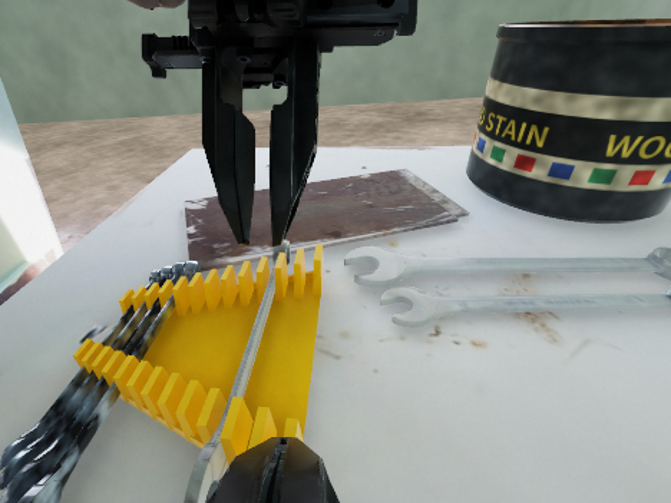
Query: How distant is the metal sheet seen at (x=460, y=211) from the silver wrench seen at (x=46, y=492)? I need it in m.
Result: Measured point to point, the silver wrench seen at (x=46, y=492) and the metal sheet seen at (x=460, y=211) are 0.272 m apart.
Query: How distant is the dark paint can seen at (x=614, y=95) from pixel (x=265, y=242)? I need it in m.
Result: Measured point to point, pixel (x=265, y=242) and the dark paint can seen at (x=614, y=95) are 0.230 m apart.
Query: How distant is pixel (x=267, y=350) from pixel (x=505, y=151)? I need it in m.
Result: Measured point to point, pixel (x=505, y=151) and pixel (x=267, y=350) are 0.233 m apart.
Query: How distant is pixel (x=577, y=272) from pixel (x=98, y=394)? I need it in m.
Result: Measured point to point, pixel (x=98, y=394) and pixel (x=577, y=272) are 0.249 m apart.
Query: How distant is pixel (x=243, y=336) from pixel (x=557, y=169)? I need it in m.
Result: Measured point to point, pixel (x=557, y=169) and pixel (x=243, y=336) are 0.238 m apart.
Query: Quick one: how much further out is the dark paint can seen at (x=614, y=95) than the silver wrench seen at (x=46, y=492)? I need it in m.
Result: The depth of the dark paint can seen at (x=614, y=95) minus the depth of the silver wrench seen at (x=46, y=492) comes out to 0.120 m.
Query: In terms of distance to the camera, which is greater: the metal sheet seen at (x=460, y=211) or pixel (x=267, y=350)?
Result: Comparing pixel (x=267, y=350) and the metal sheet seen at (x=460, y=211), the more distant object is the metal sheet seen at (x=460, y=211).
